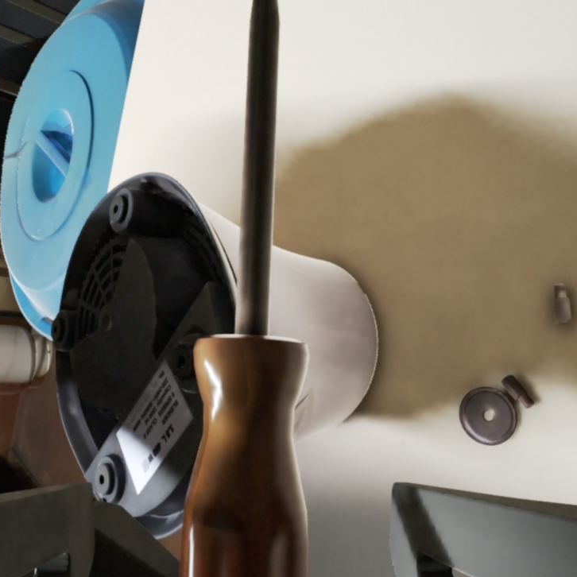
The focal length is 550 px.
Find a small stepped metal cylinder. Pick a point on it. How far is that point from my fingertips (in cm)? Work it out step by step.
Where the fingertips would meet: at (242, 516), depth ≈ 10.4 cm
Small stepped metal cylinder: at (562, 300), depth ≈ 26.7 cm
Ahead = object depth − fingertip depth = 26.7 − 10.4 = 16.3 cm
Right of the fingertips ≈ 15.6 cm
Down from the fingertips ≈ -4.2 cm
Straight-line distance = √(ahead² + right² + down²) = √(16.3² + 15.6² + (-4.2)²) = 22.9 cm
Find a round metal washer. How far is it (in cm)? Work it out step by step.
Position in the image: (488, 435)
Opposite edges: (468, 436), (507, 396)
Apparent size = √((507 − 468)² + (436 − 396)²) = 56 px
Physical size ≈ 3.1 cm
Distance from the camera = focal length × physical size ÷ apparent size = 550 × 3.1 ÷ 56 = 30.4 cm
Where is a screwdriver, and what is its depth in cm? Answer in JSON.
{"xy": [243, 416], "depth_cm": 10.9}
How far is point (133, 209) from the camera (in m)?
0.290
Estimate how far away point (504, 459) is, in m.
0.287
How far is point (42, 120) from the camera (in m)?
0.883
